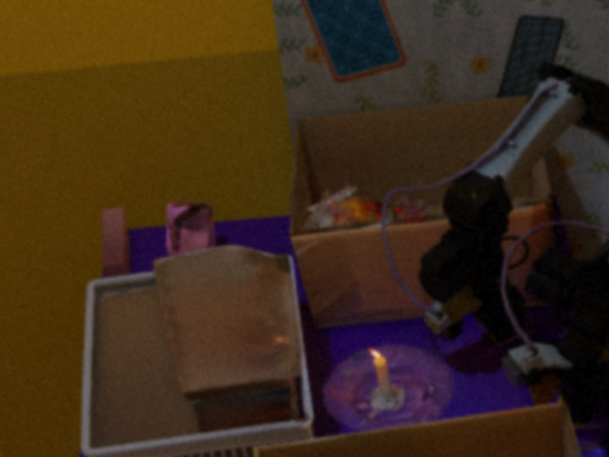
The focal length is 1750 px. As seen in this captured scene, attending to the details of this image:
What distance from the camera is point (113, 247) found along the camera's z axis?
280.9 centimetres

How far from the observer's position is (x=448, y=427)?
2189mm

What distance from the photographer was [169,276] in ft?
8.47

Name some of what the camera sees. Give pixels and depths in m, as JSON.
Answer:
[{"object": "white plastic basket", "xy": [169, 419], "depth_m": 2.350}]

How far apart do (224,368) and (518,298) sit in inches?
16.75

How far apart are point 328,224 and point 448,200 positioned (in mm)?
325

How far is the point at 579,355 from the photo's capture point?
231.0cm

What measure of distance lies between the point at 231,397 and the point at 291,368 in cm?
9.1

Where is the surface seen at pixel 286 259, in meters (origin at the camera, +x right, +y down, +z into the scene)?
(-0.026, 0.046, 2.590)

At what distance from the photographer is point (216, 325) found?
2470mm

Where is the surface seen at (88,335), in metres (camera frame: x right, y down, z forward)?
(-0.307, 0.152, 2.495)

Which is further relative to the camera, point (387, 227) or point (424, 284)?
point (387, 227)

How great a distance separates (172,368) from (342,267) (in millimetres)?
327

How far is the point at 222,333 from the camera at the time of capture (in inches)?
96.53

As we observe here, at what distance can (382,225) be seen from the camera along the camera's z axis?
96.68 inches

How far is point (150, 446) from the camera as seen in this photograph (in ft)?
7.49

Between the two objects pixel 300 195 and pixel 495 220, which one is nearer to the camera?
pixel 495 220

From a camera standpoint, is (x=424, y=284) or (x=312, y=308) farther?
(x=312, y=308)
